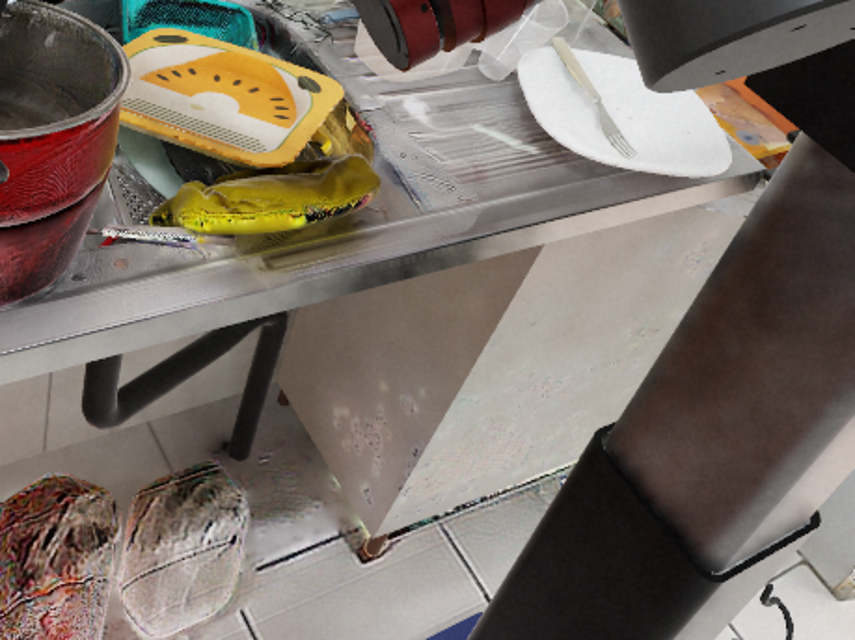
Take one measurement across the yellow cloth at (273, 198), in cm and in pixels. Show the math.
Actual size ≈ 19.2 cm
Edges: (149, 219), (381, 181)
Size in pixels = √((381 − 149)² + (219 − 181)²) = 235 px
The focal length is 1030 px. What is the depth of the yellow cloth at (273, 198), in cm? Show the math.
Depth = focal length × actual size ÷ size in pixels = 1030 × 19.2 ÷ 235 = 84.2 cm
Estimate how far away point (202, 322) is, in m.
0.77
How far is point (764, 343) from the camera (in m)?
0.77
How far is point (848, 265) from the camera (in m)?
0.70
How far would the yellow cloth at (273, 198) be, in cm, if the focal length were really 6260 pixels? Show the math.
Depth = focal length × actual size ÷ size in pixels = 6260 × 19.2 ÷ 235 = 511.5 cm
